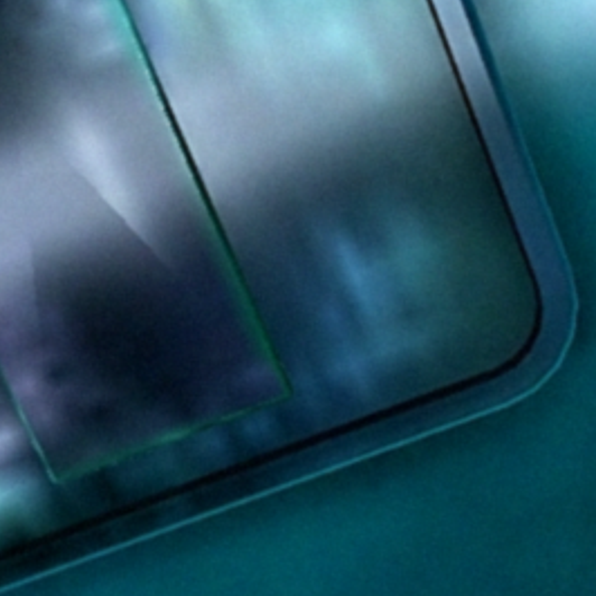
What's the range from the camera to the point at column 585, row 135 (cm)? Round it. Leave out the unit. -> 11
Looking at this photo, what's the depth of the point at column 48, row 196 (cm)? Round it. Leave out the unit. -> 11
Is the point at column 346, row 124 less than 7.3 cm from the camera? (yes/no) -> No.
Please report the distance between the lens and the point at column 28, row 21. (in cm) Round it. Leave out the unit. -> 11
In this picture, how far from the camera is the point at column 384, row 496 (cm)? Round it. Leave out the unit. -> 12
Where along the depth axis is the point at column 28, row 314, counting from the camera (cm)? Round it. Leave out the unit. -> 11
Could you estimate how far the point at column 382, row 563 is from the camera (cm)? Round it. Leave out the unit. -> 12
